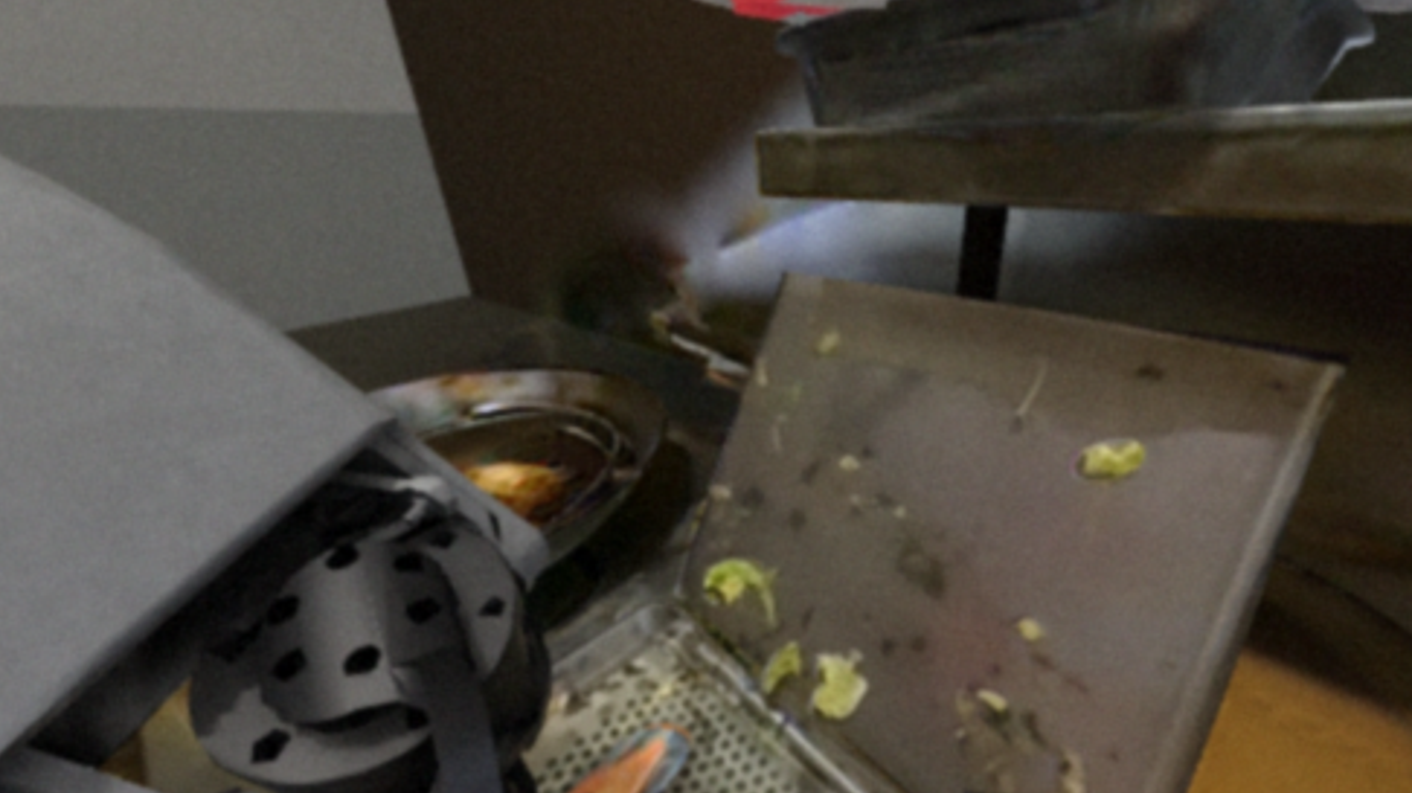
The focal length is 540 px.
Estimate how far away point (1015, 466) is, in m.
0.264
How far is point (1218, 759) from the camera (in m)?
0.293
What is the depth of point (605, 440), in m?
0.649
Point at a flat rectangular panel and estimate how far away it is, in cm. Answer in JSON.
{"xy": [1038, 692], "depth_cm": 24.6}
